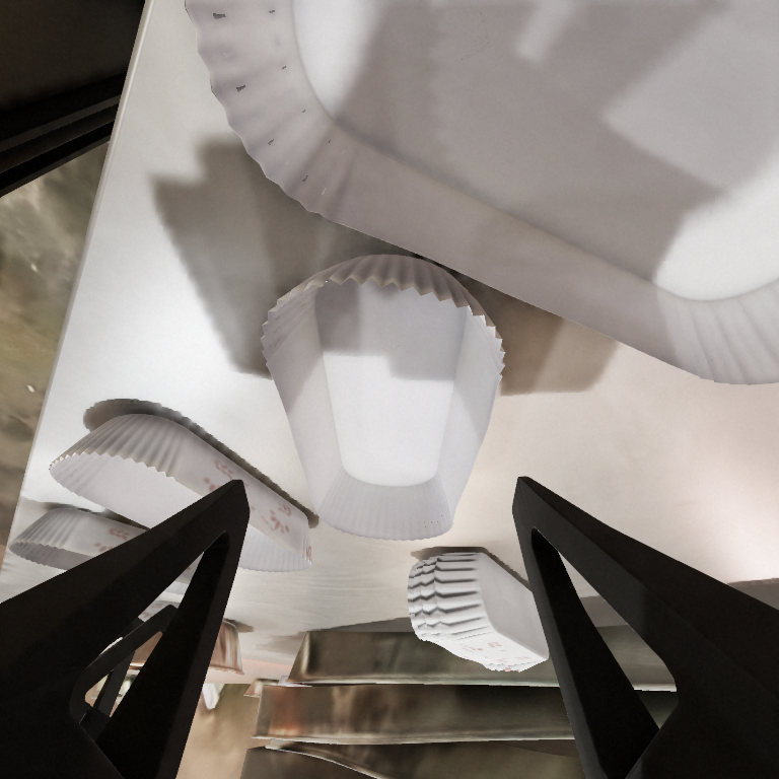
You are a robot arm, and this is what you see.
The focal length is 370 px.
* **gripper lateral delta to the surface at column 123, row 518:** Left: 8 in
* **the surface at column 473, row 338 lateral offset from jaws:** Right: 1 in
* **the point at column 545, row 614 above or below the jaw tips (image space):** Below
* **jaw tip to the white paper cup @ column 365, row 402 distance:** 2 in
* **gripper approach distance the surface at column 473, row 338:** 1 in
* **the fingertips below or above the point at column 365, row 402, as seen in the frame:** Below
